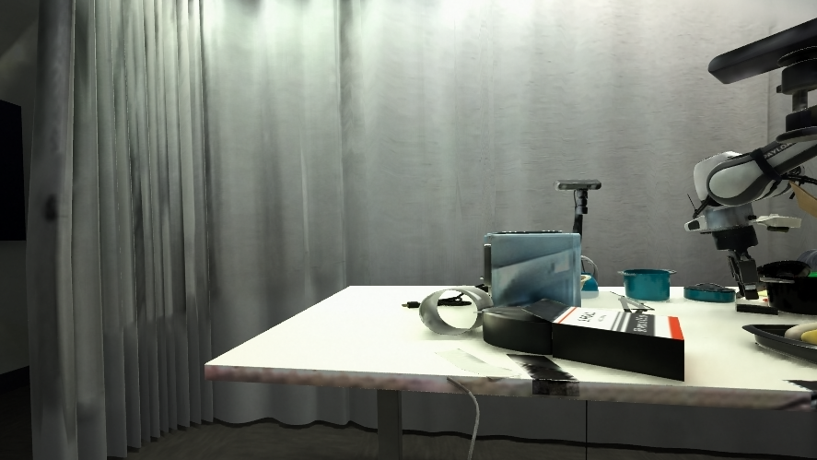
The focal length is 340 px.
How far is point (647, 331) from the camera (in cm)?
49.4
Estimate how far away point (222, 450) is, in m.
1.576
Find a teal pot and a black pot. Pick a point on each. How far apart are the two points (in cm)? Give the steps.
Teal pot: pixel (640, 290), depth ≈ 100.0 cm
Black pot: pixel (793, 298), depth ≈ 80.3 cm
Difference in the image plane ≈ 21.5 cm
Depth difference = 100.0 − 80.3 = 19.7 cm
Straight-line distance = √(difference in the image plane² + depth difference²) = √(21.5² + 19.7²) = 29.2 cm
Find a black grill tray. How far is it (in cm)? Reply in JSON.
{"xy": [795, 347], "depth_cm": 52.3}
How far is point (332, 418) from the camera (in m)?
1.747
